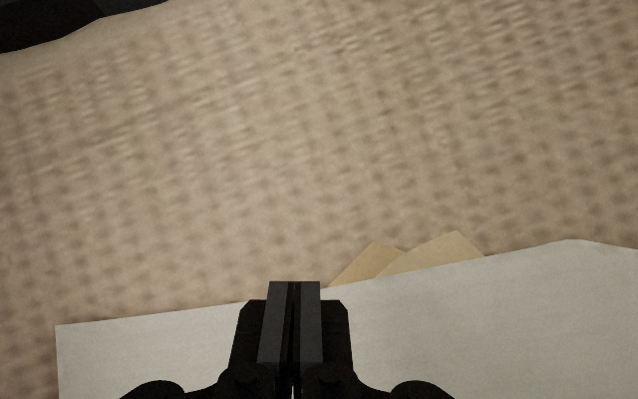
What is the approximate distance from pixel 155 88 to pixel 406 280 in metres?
0.134

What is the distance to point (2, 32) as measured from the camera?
1.090 feet

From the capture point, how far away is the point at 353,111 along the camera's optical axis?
292 mm

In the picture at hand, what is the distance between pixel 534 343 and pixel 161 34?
0.661 ft

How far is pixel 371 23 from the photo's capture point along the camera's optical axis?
0.978 ft

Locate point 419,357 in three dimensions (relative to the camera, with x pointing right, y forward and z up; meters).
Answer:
(0.039, 0.269, -0.061)

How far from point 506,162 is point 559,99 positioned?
0.115ft

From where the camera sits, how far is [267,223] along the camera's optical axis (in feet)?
0.936

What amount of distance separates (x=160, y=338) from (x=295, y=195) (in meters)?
0.079

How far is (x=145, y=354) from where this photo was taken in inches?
10.82

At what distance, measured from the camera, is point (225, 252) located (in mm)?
284

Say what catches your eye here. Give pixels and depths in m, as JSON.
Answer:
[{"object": "cream paper", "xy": [391, 259], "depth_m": 0.279}]

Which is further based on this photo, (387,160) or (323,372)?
(387,160)

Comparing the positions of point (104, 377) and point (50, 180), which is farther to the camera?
point (50, 180)

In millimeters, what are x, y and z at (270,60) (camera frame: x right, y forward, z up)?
(-21, 298, 60)

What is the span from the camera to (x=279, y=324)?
6.51 inches

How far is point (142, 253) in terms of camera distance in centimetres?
28.6

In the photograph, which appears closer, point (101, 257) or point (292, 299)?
point (292, 299)
